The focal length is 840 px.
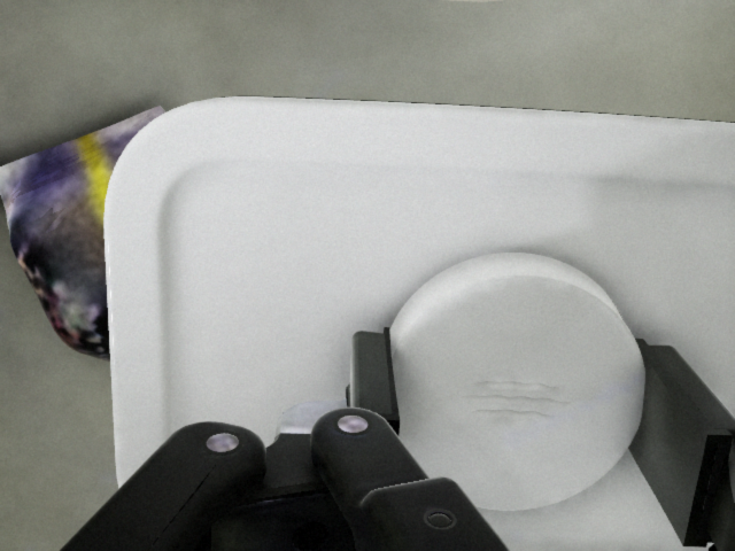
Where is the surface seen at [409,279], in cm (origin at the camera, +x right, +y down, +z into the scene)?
(0.8, 0.1, 16.5)

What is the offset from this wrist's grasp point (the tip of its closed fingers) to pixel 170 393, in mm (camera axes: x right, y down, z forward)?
(-68, 5, 0)

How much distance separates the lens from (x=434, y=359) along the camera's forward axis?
0.516 feet

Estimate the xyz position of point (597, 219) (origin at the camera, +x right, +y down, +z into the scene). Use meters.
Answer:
(0.044, -0.011, 0.161)

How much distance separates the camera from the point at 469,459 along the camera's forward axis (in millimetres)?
164

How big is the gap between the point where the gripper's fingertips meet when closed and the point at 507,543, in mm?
42

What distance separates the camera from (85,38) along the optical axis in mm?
336

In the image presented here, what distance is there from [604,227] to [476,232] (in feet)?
0.081

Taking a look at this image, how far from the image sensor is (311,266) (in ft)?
0.539

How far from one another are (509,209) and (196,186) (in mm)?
60

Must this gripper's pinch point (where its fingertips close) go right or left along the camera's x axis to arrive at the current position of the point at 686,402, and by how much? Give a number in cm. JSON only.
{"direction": "right", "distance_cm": 2.6}

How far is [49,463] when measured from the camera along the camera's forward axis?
0.400m

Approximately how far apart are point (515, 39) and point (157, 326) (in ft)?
0.740

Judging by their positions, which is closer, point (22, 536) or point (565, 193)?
point (565, 193)

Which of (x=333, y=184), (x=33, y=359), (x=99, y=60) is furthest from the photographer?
(x=33, y=359)

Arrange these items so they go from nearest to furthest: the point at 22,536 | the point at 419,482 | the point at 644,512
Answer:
the point at 419,482 < the point at 644,512 < the point at 22,536

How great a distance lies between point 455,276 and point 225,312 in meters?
0.046

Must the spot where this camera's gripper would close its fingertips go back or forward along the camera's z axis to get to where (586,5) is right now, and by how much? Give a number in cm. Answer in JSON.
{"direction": "forward", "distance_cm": 16.2}

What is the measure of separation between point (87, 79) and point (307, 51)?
0.296 ft

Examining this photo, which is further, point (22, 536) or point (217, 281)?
point (22, 536)

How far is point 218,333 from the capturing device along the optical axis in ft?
0.555

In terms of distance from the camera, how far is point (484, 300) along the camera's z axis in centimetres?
15.3

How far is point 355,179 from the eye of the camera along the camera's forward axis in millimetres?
158

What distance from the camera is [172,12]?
33.3 cm

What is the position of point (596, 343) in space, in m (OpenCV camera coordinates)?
(0.043, 0.013, 0.156)

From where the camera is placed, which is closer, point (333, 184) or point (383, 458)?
point (383, 458)

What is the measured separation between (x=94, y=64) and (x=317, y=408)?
25.0 centimetres
